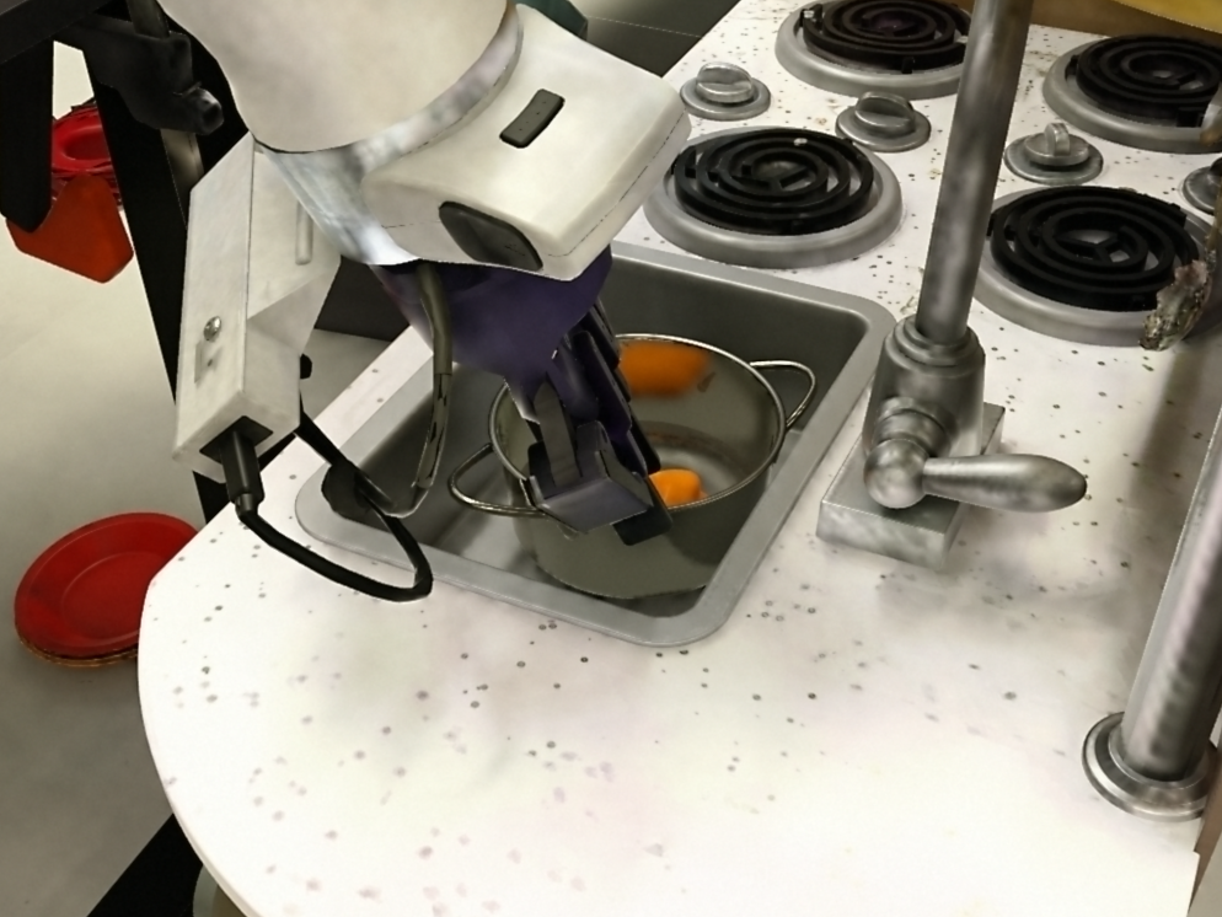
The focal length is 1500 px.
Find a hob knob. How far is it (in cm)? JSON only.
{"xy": [1052, 138], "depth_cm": 79.6}
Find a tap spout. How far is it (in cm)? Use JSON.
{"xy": [1003, 4], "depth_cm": 49.2}
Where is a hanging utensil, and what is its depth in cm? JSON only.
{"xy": [1167, 325], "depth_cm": 57.6}
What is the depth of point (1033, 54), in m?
0.915
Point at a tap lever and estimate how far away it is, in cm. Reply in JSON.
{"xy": [899, 470], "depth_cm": 53.8}
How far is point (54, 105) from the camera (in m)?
2.178
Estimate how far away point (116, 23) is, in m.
0.710
